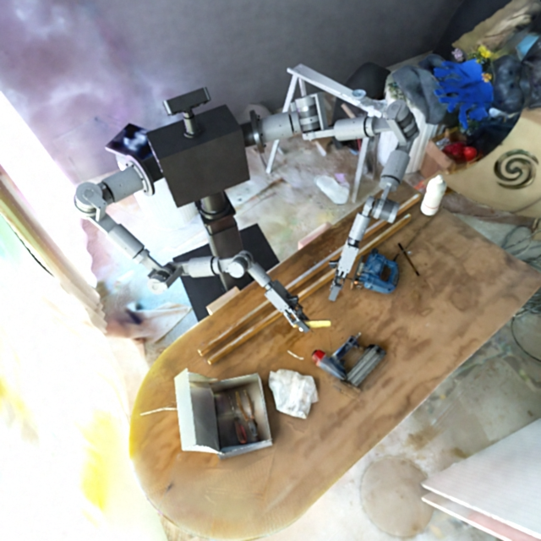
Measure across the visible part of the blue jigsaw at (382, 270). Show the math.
True size ≈ 18.5 cm
Edges: (356, 268), (398, 272)
Apparent size = √((398 - 356)² + (272 - 268)²) = 42 px
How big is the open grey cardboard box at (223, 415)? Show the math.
True size ≈ 27.2 cm
Edges: (219, 381), (228, 457)
Apparent size = √((228 - 219)² + (457 - 381)²) = 77 px
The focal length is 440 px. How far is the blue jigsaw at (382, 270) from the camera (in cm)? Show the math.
Distance from the camera = focal length · true size / apparent size = 440 · 18.5 / 42 = 193.8 cm
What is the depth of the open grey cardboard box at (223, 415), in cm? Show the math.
Distance from the camera = focal length · true size / apparent size = 440 · 27.2 / 77 = 155.4 cm
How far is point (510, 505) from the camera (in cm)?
157.3
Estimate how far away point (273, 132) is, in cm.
164.9
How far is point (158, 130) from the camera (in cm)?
160.0
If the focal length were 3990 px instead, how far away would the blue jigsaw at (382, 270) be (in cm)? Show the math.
Distance from the camera = focal length · true size / apparent size = 3990 · 18.5 / 42 = 1757.5 cm
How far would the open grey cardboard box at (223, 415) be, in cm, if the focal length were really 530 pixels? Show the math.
Distance from the camera = focal length · true size / apparent size = 530 · 27.2 / 77 = 187.2 cm
